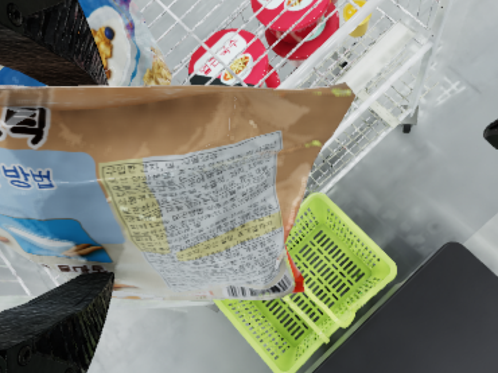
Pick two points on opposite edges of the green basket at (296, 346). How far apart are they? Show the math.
True size ≈ 34.3 cm
Edge pixels: (249, 342), (359, 228)
Size in the image = √((359 - 249)² + (342 - 228)²) = 158 px
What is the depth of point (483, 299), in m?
0.790
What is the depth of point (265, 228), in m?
0.175
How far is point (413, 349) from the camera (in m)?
0.796
